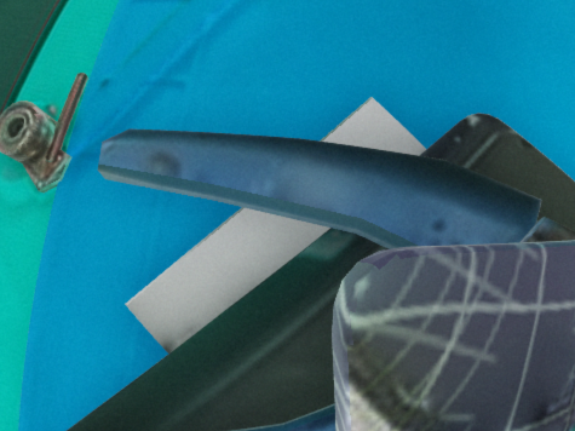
Depth-wise, of pixel x=386, y=138 and the blue handled cutters seen at x=402, y=213, the nearer is the blue handled cutters seen at x=402, y=213.
For pixel x=349, y=203 versus pixel x=524, y=57, closer to the camera is pixel x=349, y=203.
The small brown metal fitting seen at x=36, y=130 appears at a camera distance of 10.0 centimeters.
The distance separating the blue handled cutters seen at x=402, y=213 and the small brown metal fitting seen at x=36, y=130 is roughly 9.2 centimeters.
The direct distance between pixel x=524, y=57 and pixel x=291, y=363 works out to 10.7 centimeters.
